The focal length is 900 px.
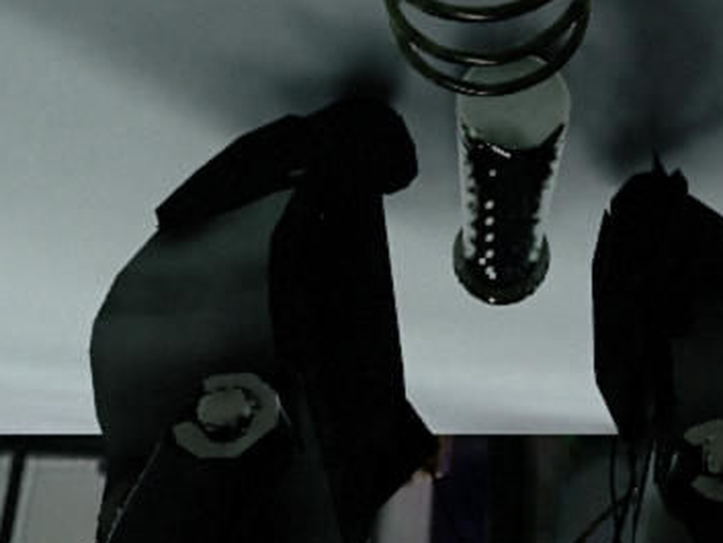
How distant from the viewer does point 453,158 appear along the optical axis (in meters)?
0.126

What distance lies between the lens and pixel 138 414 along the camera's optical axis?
92 millimetres

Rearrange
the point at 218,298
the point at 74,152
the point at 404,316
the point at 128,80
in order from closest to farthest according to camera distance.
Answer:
1. the point at 218,298
2. the point at 128,80
3. the point at 74,152
4. the point at 404,316

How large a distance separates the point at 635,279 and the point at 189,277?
5.2cm

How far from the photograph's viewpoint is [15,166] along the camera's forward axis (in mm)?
144

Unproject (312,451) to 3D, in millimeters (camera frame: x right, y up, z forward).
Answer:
(-5, -18, 93)

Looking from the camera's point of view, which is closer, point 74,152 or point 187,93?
point 187,93

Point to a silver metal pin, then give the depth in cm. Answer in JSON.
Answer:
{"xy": [496, 154], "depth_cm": 8.9}

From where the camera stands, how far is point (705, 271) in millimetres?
98

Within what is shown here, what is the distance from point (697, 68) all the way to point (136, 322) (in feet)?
0.206

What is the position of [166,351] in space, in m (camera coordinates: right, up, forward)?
(-0.018, -0.007, 0.087)

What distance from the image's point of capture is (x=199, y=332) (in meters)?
0.086

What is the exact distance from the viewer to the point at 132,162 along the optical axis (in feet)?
0.452

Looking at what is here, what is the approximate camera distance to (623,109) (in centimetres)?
10.5

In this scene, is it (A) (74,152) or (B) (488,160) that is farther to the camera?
(A) (74,152)

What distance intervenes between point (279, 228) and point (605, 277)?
43 mm

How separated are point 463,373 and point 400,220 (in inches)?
8.64

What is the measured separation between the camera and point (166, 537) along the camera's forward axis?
71 millimetres
